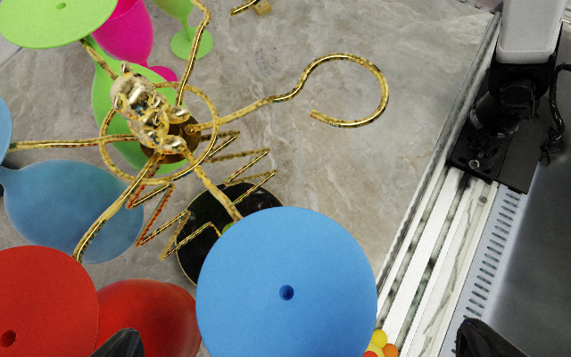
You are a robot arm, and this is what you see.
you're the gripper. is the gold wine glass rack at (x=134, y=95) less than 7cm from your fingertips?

nope

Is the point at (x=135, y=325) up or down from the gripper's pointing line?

In the gripper frame, the vertical direction toward the point at (x=135, y=325) is down.

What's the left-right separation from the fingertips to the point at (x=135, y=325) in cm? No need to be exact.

Roughly 9cm to the left for the point at (x=135, y=325).

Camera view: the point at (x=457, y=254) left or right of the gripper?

For the point at (x=457, y=254), it's right.

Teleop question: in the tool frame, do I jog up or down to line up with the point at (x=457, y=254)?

For pointing at the point at (x=457, y=254), the required vertical shift in the gripper's frame is down.

